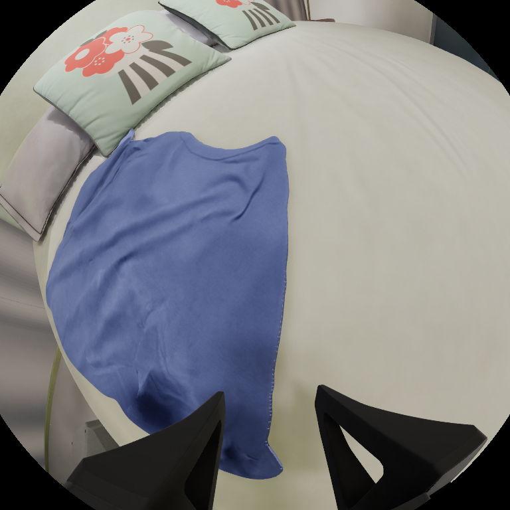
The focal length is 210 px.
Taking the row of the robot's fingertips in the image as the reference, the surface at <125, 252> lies above it.
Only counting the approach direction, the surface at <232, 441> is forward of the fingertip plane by 1in.
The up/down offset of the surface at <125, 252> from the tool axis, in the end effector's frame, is 3in up.
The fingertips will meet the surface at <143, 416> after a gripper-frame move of 4in to the left, 3in down and 2in forward.
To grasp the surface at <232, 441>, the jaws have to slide left.
